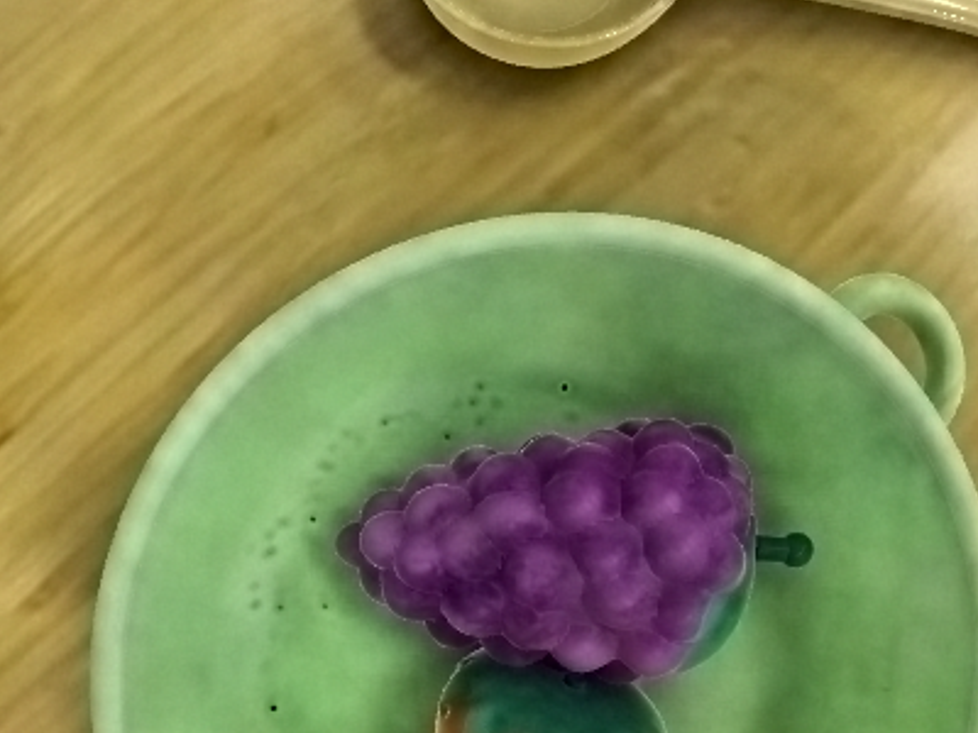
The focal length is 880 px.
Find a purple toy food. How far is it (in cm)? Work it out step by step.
Pixel: (446, 548)
Edge pixels: (364, 593), (757, 530)
Span in pixels = √((757 - 364)² + (593 - 530)²) = 398 px
Actual span ≈ 7.3 cm
Distance = focal length · actual span / span in pixels = 880 · 7.3 / 398 = 16.1 cm
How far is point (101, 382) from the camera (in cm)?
19.5
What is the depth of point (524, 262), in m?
0.15
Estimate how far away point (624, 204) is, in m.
0.20
